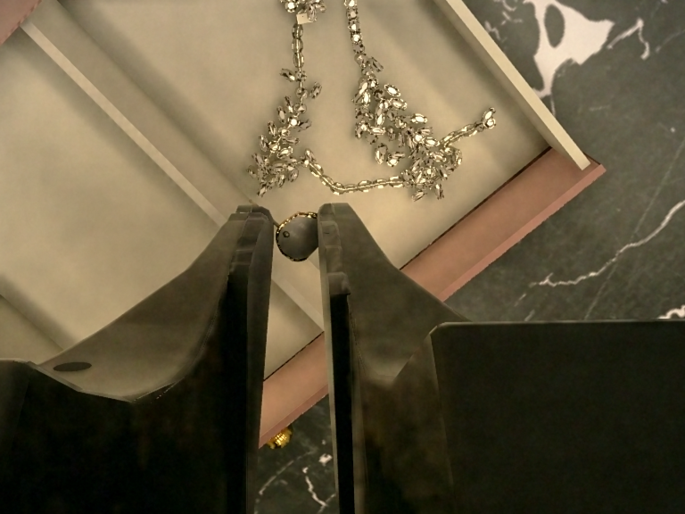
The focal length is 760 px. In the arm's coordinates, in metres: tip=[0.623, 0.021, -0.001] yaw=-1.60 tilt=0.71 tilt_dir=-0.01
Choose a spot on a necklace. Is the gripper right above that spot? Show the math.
Necklace: pixel (263, 179)
Spot straight below the gripper: (306, 131)
Offset right in the picture ≈ -0.012 m
Offset up in the picture ≈ -0.011 m
Picture right, in the arm's axes = (cos(yaw), sin(yaw)) = (cos(-1.60), sin(-1.60)) = (-0.029, -1.000)
Picture up, in the arm's axes = (-sin(yaw), cos(yaw)) = (1.000, -0.029)
Move = offset right × picture right + offset up × picture up = -0.012 × (-0.029, -1.000) + (-0.011) × (1.000, -0.029) = (-0.011, 0.012) m
Target = tip + move = (0.623, 0.021) + (-0.011, 0.012) = (0.612, 0.033) m
Length of the move = √((-0.011)² + 0.012²) = 0.016 m
Lined up (within 0.02 m)? 0.016 < 0.02, so yes
